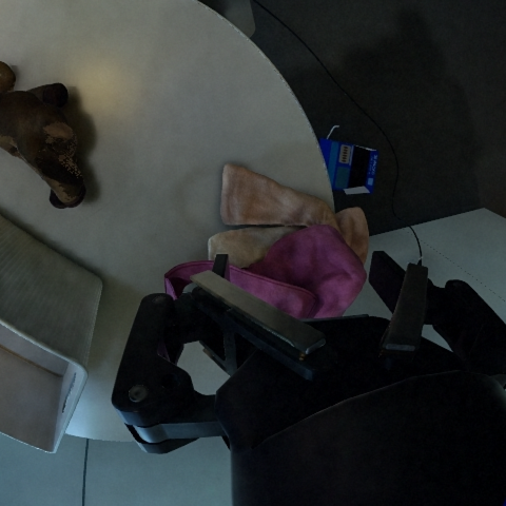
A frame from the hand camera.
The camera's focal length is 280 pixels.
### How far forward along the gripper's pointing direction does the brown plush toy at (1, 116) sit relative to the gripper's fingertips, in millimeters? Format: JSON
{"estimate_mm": 61}

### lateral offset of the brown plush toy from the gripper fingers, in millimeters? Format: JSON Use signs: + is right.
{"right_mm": -276}

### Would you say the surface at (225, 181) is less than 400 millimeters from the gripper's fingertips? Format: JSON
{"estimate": true}

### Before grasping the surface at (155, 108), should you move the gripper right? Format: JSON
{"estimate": false}

